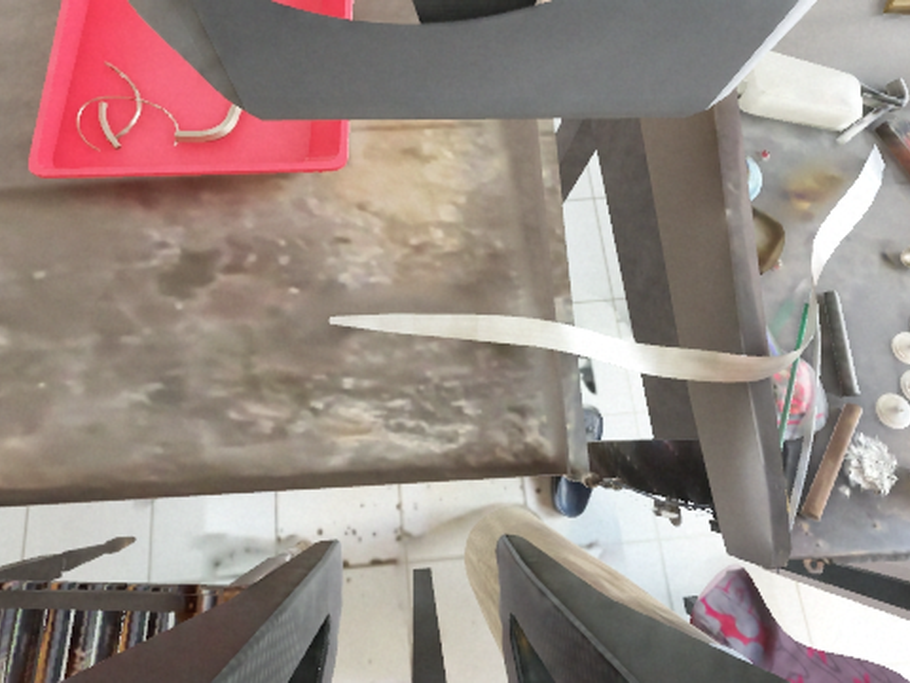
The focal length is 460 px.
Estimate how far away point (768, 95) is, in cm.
41.5
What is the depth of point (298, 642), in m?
0.06
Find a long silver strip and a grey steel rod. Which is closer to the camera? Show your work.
Long silver strip: at (495, 327), depth ≈ 33.4 cm
Grey steel rod: at (840, 344), depth ≈ 37.5 cm
Depths: 33.4 < 37.5
Closer: long silver strip
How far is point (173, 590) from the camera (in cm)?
69.0
